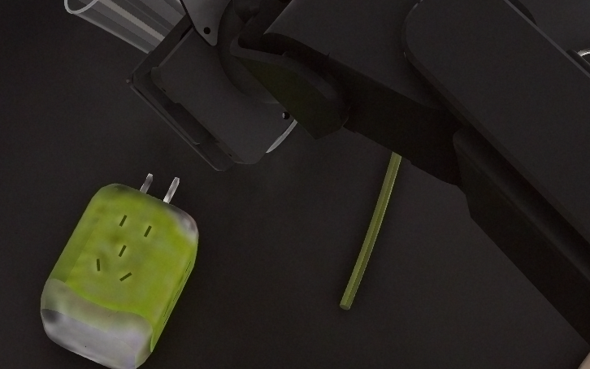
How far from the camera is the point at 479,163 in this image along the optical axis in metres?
0.412

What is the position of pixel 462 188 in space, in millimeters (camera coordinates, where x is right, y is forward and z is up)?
(68, 481, -1)

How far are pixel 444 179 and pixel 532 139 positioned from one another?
0.080m

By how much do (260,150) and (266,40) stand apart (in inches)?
3.63

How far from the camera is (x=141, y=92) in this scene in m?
0.562

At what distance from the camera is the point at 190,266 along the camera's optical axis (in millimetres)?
594

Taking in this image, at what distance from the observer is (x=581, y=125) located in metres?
0.399

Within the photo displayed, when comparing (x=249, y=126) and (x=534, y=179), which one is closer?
(x=534, y=179)

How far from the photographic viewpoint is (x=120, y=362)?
567mm

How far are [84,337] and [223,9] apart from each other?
0.166 meters

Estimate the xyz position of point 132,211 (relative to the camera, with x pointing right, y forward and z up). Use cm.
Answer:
(-7.8, 56.8, -1.3)

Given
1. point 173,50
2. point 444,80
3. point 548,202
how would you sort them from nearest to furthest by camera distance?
point 548,202, point 444,80, point 173,50

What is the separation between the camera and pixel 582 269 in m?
0.384

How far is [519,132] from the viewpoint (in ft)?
1.322

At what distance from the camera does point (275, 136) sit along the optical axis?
56.5 centimetres

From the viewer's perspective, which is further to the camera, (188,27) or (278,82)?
(188,27)

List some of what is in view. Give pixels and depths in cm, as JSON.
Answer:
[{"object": "clear drinking glass", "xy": [141, 13], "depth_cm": 63.9}]

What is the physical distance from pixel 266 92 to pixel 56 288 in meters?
0.133
